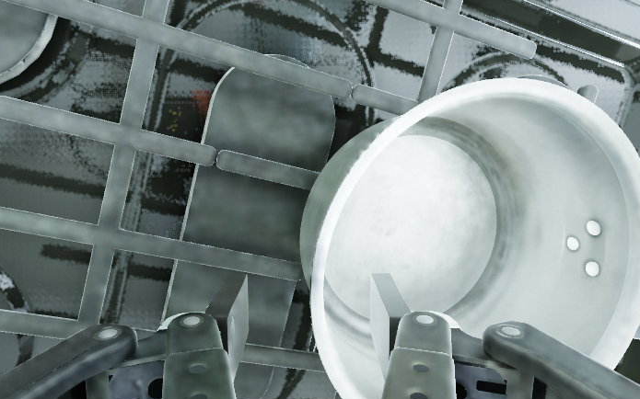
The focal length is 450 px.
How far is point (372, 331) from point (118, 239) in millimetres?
138

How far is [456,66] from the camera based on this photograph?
0.315 m

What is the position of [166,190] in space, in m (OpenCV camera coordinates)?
(-0.096, -0.005, 0.274)

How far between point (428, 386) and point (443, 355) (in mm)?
12

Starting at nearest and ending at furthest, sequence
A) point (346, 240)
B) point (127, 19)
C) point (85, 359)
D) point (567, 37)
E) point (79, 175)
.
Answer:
point (85, 359), point (127, 19), point (346, 240), point (79, 175), point (567, 37)

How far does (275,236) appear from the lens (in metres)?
0.270

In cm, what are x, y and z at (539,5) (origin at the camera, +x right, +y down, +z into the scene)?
(14.9, -13.2, 30.6)

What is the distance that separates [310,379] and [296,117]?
191 millimetres

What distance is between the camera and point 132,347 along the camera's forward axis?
102 mm

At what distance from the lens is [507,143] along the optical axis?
0.776ft

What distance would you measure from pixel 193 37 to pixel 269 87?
0.182ft

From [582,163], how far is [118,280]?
0.266 meters

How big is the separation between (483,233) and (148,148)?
19.2cm

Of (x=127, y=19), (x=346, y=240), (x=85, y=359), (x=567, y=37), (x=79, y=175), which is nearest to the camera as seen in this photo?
(x=85, y=359)

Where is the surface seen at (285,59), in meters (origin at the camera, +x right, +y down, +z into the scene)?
(-0.020, -0.081, 0.256)

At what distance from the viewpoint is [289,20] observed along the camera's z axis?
27.7cm

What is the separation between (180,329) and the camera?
10.4 cm

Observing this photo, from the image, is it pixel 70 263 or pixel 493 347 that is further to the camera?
pixel 70 263

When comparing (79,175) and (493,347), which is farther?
(79,175)

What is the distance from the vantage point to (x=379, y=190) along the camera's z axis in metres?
0.244

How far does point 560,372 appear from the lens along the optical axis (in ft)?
0.288

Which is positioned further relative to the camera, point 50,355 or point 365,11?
point 365,11

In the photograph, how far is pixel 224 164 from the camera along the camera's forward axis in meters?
0.225
